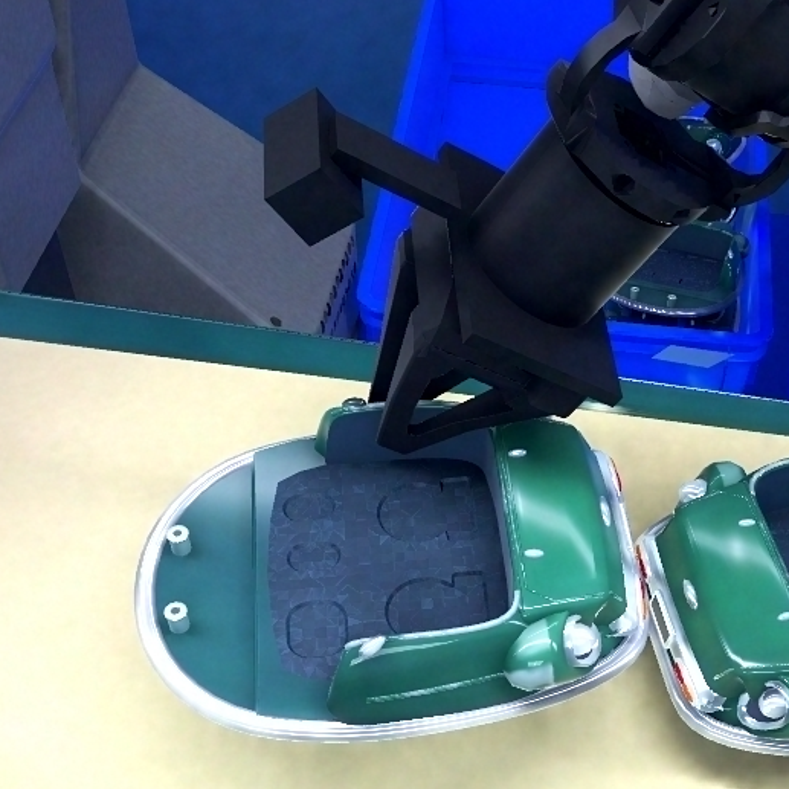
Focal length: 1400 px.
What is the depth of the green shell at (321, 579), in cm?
53.2
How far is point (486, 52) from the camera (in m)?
1.75
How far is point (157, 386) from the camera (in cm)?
70.5
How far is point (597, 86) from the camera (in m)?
0.47
